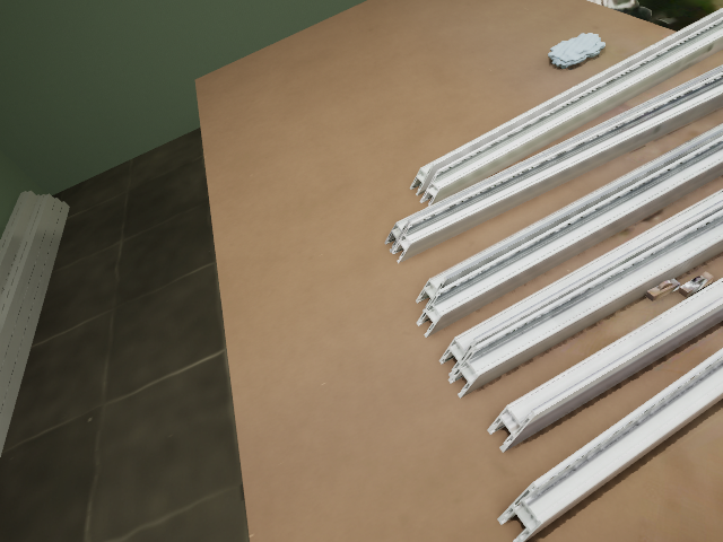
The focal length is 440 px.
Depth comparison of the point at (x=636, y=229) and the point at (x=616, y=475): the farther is the point at (x=636, y=229).
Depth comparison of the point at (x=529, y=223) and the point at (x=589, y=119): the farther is the point at (x=589, y=119).
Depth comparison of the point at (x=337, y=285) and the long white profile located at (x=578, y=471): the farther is the point at (x=337, y=285).
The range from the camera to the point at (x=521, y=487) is fifty-five centimetres.
